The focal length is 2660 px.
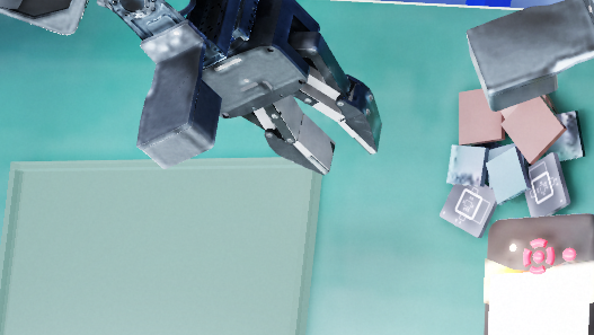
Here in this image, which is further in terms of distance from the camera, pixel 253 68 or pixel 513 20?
pixel 253 68

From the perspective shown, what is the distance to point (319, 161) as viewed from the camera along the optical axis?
189.7 centimetres

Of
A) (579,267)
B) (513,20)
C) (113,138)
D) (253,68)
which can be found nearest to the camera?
(579,267)

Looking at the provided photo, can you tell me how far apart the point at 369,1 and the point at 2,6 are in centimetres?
32.2

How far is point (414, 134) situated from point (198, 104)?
0.264 m

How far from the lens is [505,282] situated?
1.434 meters

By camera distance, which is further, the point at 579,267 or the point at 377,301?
the point at 377,301

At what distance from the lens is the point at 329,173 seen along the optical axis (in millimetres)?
1995

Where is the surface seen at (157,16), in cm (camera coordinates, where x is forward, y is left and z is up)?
(176.8, 9.3, 10.0)

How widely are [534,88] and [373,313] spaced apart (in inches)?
16.37

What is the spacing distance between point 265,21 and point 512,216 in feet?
0.759

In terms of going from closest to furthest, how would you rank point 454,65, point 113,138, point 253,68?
point 253,68 → point 454,65 → point 113,138

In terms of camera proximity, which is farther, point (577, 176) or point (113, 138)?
point (113, 138)

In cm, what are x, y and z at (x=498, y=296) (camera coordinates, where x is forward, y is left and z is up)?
(143.5, -10.9, -6.9)

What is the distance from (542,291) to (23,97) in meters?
0.874

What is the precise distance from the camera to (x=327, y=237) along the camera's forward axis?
6.511 feet

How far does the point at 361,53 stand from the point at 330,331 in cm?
21.0

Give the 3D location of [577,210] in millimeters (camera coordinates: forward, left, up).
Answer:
(1855, -196, -30)

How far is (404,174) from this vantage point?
195.2cm

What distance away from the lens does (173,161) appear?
1753 mm

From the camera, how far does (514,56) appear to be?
1.565 m

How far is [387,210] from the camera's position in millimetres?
1956

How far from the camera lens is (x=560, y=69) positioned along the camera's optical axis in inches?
61.31
